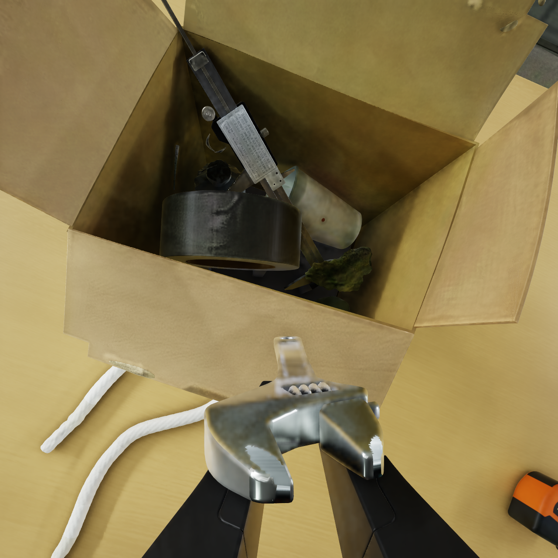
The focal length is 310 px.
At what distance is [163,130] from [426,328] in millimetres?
427

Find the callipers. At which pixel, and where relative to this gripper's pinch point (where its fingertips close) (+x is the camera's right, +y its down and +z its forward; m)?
(256,161), offset (-0.027, -0.144, 0.165)

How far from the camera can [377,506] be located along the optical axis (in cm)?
6.4

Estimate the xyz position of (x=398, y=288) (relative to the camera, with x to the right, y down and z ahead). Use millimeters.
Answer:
(104, 8, 272)

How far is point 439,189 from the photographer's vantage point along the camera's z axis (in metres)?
0.280

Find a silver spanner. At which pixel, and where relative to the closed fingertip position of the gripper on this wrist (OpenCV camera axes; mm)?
[344, 416], offset (7, -10, -47)

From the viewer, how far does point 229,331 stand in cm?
21.5

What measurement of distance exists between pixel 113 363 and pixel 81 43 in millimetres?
204

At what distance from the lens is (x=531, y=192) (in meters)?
0.175

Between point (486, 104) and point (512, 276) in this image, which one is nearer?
point (512, 276)

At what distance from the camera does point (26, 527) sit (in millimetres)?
362

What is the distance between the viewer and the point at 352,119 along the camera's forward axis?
0.262m

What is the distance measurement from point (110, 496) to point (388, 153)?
49.6 centimetres

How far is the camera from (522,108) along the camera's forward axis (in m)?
0.551

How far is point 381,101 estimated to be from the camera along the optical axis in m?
0.240

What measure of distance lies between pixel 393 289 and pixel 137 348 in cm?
21.4

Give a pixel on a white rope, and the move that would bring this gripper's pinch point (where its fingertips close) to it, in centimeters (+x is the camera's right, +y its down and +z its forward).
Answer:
(117,444), offset (-20.0, 15.9, 25.9)

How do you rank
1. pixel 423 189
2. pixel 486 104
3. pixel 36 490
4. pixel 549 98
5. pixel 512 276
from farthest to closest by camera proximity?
1. pixel 36 490
2. pixel 423 189
3. pixel 486 104
4. pixel 549 98
5. pixel 512 276

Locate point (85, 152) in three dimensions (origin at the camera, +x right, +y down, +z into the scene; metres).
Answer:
(-0.122, -0.079, 0.197)

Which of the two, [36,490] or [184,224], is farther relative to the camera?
[36,490]
